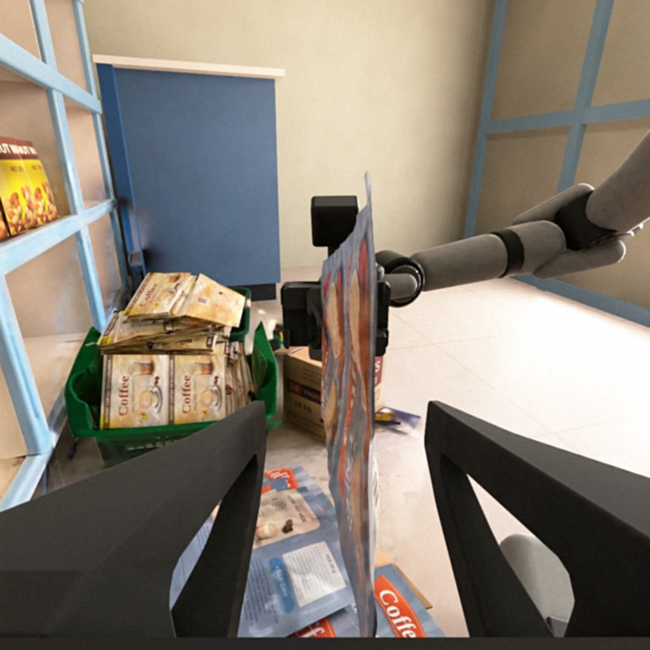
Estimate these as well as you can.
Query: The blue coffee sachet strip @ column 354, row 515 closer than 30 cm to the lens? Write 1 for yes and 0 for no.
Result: 1
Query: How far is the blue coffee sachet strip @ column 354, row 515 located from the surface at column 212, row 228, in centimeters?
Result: They're about 192.3 cm apart.
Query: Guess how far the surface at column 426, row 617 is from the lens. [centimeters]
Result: Roughly 38.8 cm.
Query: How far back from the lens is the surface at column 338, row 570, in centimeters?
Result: It's roughly 31.0 cm from the lens.
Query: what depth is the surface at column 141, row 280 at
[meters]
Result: Around 1.841 m.
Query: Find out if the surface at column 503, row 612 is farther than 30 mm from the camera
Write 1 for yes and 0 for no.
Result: 1
